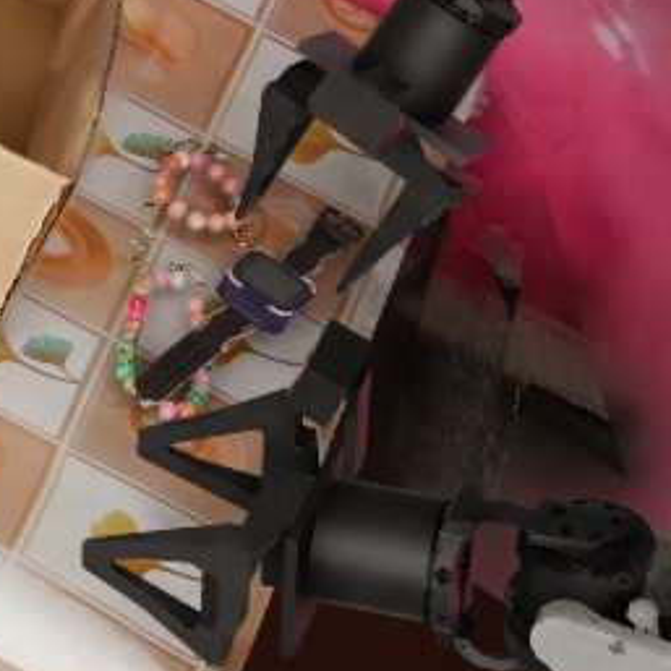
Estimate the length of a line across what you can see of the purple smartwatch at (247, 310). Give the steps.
Physical size ~ 3.7 cm
Opposite edges: (219, 282), (271, 333)
Size in the image = sqrt((271 - 219)**2 + (333 - 282)**2) = 73 px
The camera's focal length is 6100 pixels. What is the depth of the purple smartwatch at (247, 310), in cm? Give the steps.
Distance = focal length * physical size / size in the image = 6100 * 3.7 / 73 = 309.2 cm
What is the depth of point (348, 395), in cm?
271.1
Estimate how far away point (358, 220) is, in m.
3.21
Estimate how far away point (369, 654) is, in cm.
354.3
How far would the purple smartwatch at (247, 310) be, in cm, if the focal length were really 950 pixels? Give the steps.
Distance = focal length * physical size / size in the image = 950 * 3.7 / 73 = 48.2 cm
